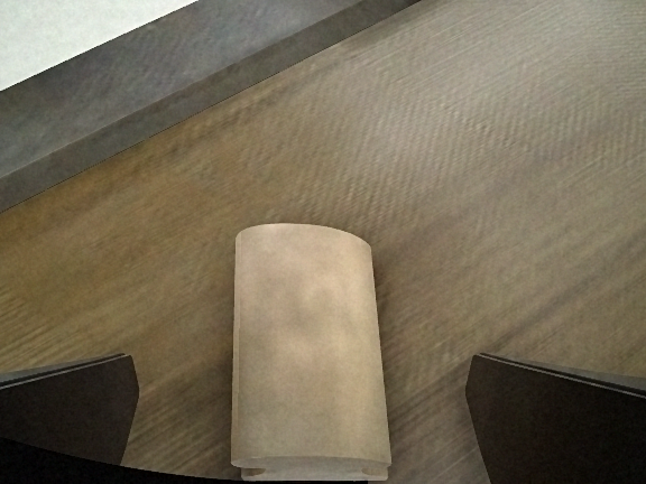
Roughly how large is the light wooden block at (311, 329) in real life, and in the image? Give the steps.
Real size ~ 5.4 cm
Opposite edges: (311, 225), (311, 480)
Apparent size = 480 - 225 = 255 px
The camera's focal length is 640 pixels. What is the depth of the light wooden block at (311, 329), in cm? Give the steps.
Depth = focal length * real size / apparent size = 640 * 5.4 / 255 = 13.6 cm
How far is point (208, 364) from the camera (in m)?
0.16
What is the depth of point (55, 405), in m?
0.09
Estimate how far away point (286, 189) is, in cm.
18.2
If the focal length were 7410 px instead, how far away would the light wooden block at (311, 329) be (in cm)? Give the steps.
Depth = focal length * real size / apparent size = 7410 * 5.4 / 255 = 156.9 cm
